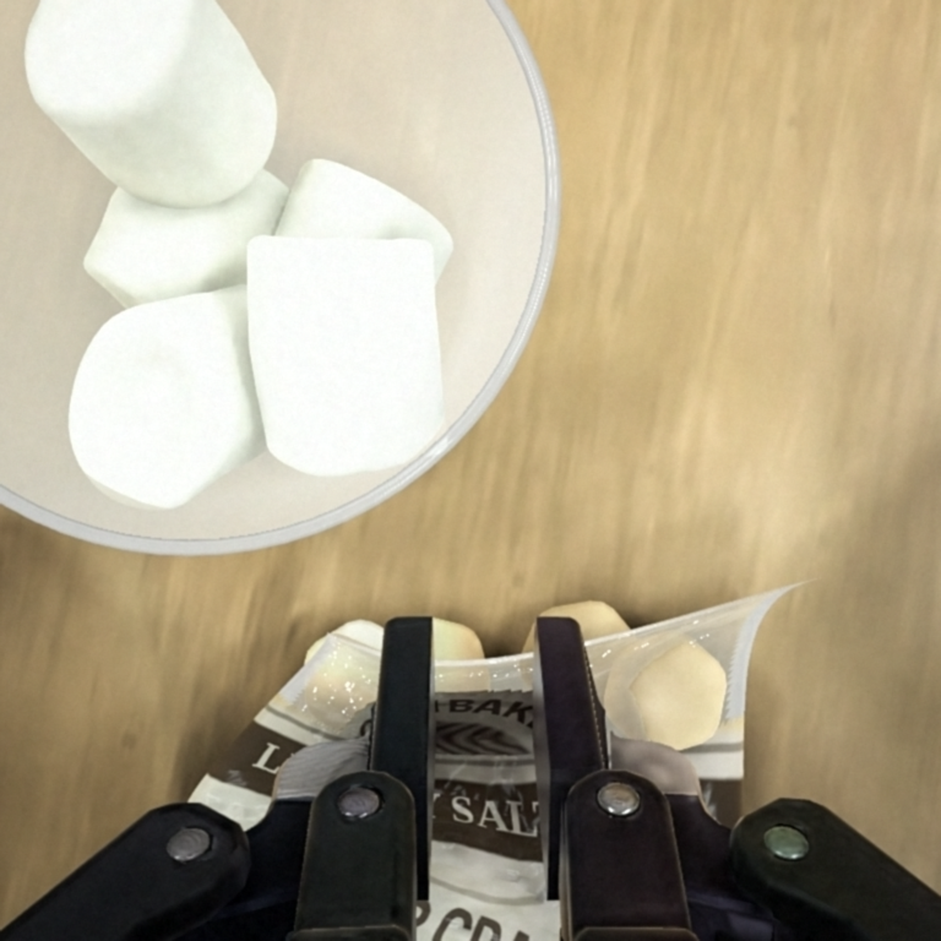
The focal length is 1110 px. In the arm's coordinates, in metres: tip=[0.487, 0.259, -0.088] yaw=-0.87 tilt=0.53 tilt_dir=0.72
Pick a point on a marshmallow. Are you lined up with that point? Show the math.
Marshmallow: at (145, 60)
Going straight down, the gripper lands at: (483, 663)
Error right in the picture ≈ -0.046 m
Error up in the picture ≈ 0.083 m
Picture right, in the arm's axes = (cos(yaw), sin(yaw)) = (cos(-0.87), sin(-0.87)) = (0.645, -0.764)
Picture up, in the arm's axes = (-sin(yaw), cos(yaw)) = (0.764, 0.645)
Move = error right · picture right + error up · picture up = -0.046 · (0.645, -0.764) + 0.083 · (0.764, 0.645) = (0.034, 0.089) m
Goal = tip + move = (0.487, 0.259) + (0.034, 0.089) = (0.521, 0.348) m
Length of the move = √(0.034² + 0.089²) = 0.095 m
Lined up (within 0.02 m)? 0.095 ≥ 0.02, so no
